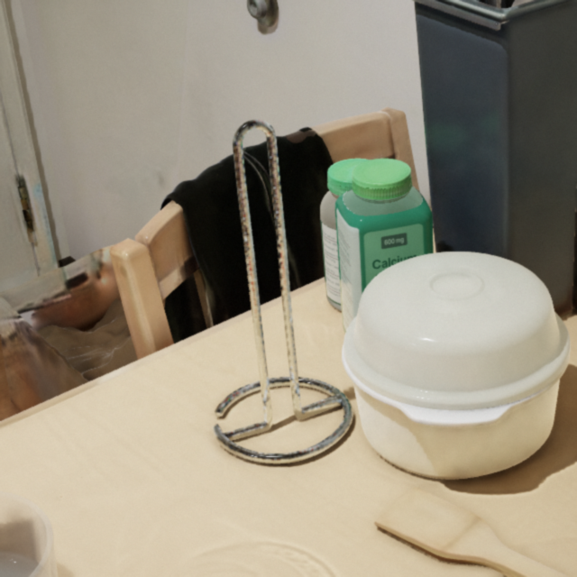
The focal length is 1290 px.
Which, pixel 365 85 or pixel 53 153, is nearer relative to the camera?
pixel 365 85

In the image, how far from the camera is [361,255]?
49.77 inches

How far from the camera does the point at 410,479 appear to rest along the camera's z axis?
1.160 metres

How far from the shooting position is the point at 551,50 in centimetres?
120.4

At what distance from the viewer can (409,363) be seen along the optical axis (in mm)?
1107

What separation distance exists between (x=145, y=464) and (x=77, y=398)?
0.463 ft

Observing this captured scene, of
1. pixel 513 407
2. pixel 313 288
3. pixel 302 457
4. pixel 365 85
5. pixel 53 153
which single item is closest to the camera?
pixel 513 407

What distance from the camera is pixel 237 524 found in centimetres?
112.6

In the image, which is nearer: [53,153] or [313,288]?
[313,288]

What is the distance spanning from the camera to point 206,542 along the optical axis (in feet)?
3.638

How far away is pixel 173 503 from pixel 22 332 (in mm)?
1396

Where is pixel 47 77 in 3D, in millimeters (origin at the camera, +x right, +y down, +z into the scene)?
(-513, -450, 2751)

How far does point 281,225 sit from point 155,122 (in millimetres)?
1323

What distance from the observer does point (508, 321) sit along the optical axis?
1.106 metres

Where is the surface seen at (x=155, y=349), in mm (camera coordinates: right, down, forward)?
(-145, 67, 1413)

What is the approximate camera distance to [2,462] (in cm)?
122.9

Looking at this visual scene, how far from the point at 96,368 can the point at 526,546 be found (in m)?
1.447
